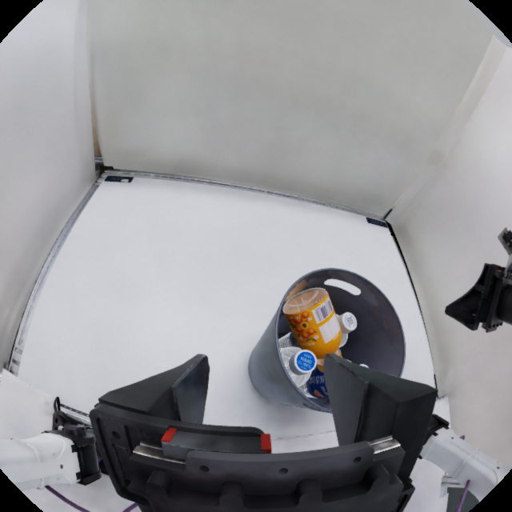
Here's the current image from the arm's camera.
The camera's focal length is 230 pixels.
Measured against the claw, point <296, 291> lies right.
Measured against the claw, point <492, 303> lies right.
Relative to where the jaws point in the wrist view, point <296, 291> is 0.051 m up.
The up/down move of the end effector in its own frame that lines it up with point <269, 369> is 0.047 m down.
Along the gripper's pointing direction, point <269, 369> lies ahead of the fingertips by 0.139 m.
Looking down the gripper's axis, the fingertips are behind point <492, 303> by 0.063 m.
